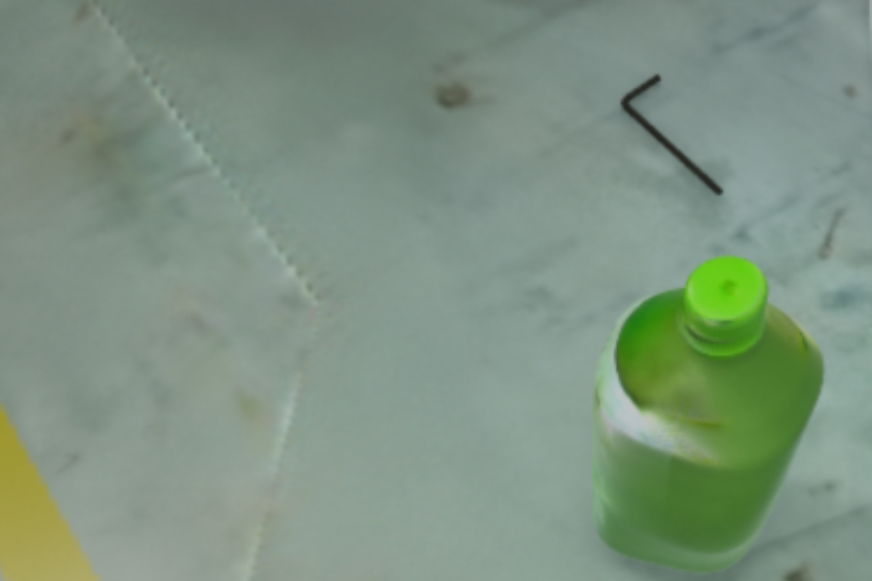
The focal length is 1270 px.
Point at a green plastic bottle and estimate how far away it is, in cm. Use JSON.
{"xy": [663, 447], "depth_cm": 50.3}
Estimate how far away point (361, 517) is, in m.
0.67
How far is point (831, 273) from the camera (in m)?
0.70
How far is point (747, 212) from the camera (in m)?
0.72
